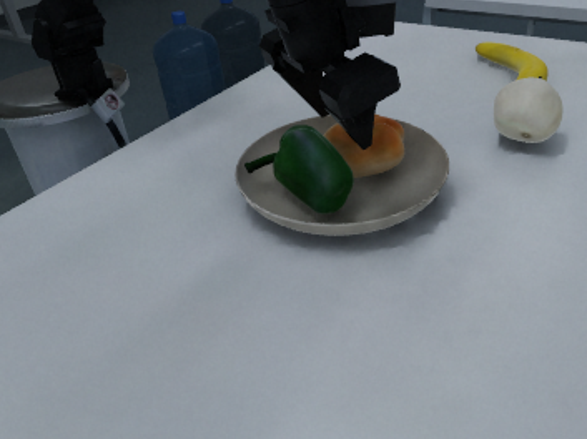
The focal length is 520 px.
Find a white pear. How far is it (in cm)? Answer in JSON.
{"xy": [524, 113], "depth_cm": 56.7}
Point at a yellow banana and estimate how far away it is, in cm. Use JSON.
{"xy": [499, 55], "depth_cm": 80.2}
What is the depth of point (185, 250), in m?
0.494
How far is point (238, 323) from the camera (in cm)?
41.4
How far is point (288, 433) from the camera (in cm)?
33.4
